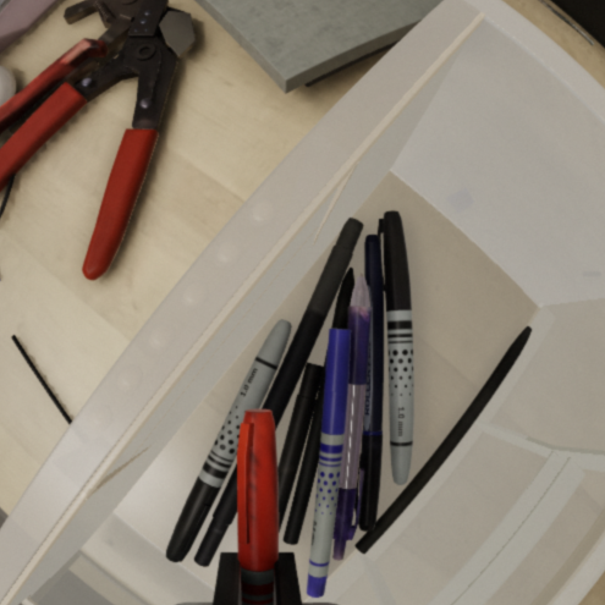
[request] How much more must the gripper move forward for its fingers to be level with the marker at (401,434) in centimetres?
[reply] 6.5 cm
[request] How much more must the gripper move forward for its fingers to be level with the red handled pliers at (159,67) in centimetres?
[reply] 6.9 cm
[request] How much more must the gripper move forward for its fingers to be level with the black pen at (297,430) in centimetres?
[reply] 6.9 cm
[request] Is the black pen at (297,430) rightward of where the gripper currently is? Return a boolean.
[reply] true
